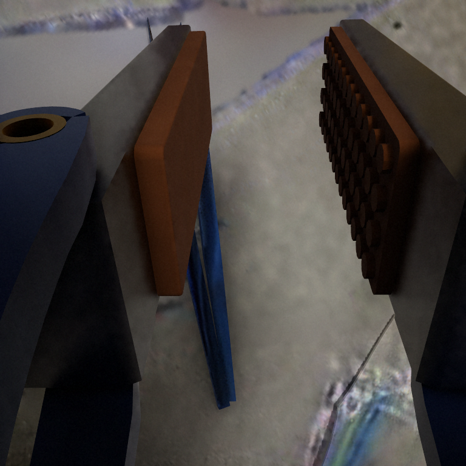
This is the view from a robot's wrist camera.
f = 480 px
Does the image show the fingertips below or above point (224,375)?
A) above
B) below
A
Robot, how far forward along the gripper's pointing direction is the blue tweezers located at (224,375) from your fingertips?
0.6 inches.
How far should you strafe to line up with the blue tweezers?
Left 0.4 inches.
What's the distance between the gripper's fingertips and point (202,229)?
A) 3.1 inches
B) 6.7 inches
A
